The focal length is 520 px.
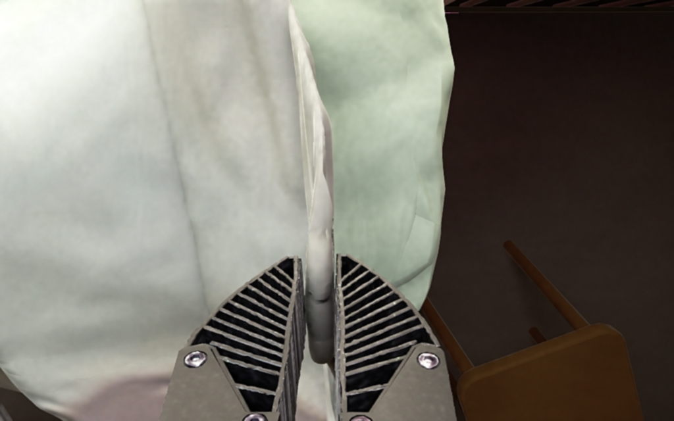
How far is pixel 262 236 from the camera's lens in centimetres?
28.4

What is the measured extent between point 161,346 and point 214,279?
65 mm

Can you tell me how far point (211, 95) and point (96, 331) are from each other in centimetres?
17.5

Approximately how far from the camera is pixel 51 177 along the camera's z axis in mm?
307

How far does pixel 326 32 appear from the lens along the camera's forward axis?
0.305m

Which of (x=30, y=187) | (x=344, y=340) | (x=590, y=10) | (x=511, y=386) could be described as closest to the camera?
(x=344, y=340)

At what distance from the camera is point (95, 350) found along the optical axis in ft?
1.113

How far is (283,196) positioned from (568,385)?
2.692 ft

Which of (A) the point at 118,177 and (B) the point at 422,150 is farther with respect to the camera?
(B) the point at 422,150

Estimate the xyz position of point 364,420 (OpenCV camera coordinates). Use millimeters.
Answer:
(6, 44, 109)

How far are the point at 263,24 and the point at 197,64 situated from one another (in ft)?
0.164

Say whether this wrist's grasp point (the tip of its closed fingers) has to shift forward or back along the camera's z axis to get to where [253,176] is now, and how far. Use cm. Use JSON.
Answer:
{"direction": "forward", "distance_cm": 10.5}

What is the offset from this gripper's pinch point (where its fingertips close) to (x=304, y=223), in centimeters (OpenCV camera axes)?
(-1.1, -1.9, 9.4)

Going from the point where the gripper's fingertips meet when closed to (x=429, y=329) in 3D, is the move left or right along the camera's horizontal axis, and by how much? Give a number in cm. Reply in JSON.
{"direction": "right", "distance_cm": 3.0}

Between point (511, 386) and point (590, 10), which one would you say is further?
point (590, 10)

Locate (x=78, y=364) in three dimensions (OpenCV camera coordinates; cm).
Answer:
(-16.9, 10.1, 34.0)

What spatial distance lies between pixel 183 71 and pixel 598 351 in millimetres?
859

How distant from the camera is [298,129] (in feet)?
0.828

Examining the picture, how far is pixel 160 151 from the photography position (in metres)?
0.307

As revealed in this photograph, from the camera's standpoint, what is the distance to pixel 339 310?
0.463ft

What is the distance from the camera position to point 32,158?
303 mm

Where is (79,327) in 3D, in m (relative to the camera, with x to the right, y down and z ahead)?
(-0.165, 0.075, 0.333)

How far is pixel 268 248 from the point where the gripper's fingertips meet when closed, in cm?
11.5

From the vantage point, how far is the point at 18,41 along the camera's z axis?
0.285 m

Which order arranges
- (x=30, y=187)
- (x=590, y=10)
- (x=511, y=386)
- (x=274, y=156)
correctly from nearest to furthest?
(x=274, y=156), (x=30, y=187), (x=511, y=386), (x=590, y=10)

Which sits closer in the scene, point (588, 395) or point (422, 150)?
point (422, 150)

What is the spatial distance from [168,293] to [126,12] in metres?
0.169
